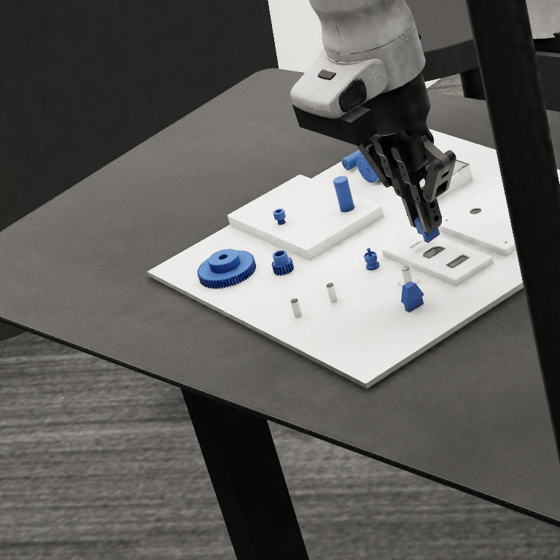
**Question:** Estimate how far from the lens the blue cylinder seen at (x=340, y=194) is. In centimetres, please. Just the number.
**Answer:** 181

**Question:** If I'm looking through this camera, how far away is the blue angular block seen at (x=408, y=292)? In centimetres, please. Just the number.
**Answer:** 163

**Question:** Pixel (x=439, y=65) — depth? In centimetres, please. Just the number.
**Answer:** 290

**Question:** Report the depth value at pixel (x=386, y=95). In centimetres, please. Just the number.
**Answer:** 158

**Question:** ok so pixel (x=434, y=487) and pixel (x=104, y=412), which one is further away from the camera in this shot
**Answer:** pixel (x=104, y=412)

